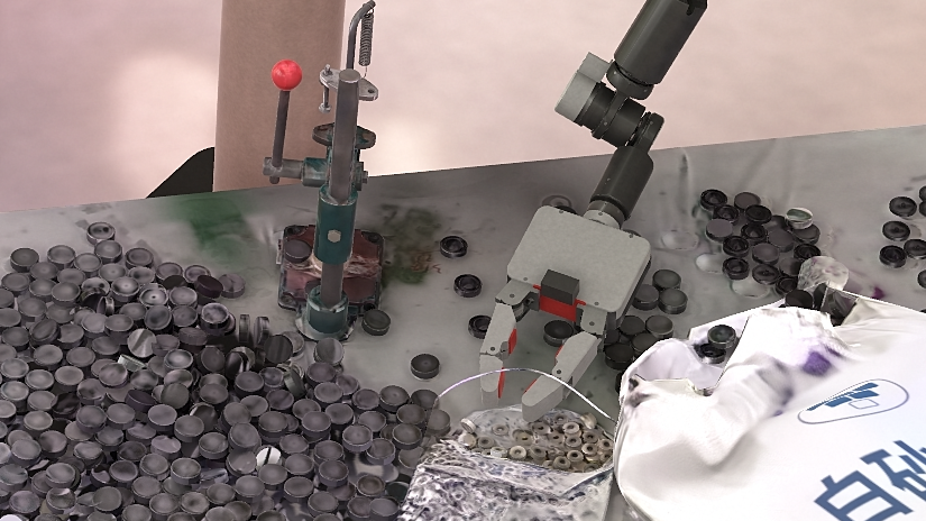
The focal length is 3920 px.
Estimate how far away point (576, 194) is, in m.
4.847
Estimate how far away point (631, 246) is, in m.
4.597
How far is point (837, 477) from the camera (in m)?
4.331
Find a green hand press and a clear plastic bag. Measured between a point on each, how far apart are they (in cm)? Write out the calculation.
Green hand press: at (349, 280), depth ≈ 467.0 cm
Clear plastic bag: at (526, 488), depth ≈ 440.2 cm
Difference across the image ≈ 32.2 cm
Depth difference = 467.0 - 440.2 = 26.8 cm
Distance = √(difference across the image² + depth difference²) = √(32.2² + 26.8²) = 41.9 cm
